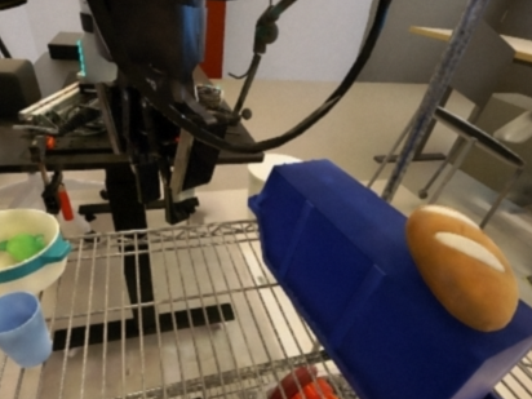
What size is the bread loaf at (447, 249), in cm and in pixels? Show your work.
Actual size ~ 11.5 cm
Edges: (413, 211), (509, 320)
Size in pixels = sqrt((509 - 413)**2 + (320 - 211)**2) = 145 px
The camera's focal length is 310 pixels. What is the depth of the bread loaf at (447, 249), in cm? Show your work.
Depth = focal length * actual size / size in pixels = 310 * 11.5 / 145 = 24.6 cm
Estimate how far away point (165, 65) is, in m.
0.198
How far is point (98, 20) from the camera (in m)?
0.103
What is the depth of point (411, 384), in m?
0.279
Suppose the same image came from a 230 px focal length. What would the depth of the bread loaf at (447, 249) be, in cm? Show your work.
Depth = focal length * actual size / size in pixels = 230 * 11.5 / 145 = 18.2 cm
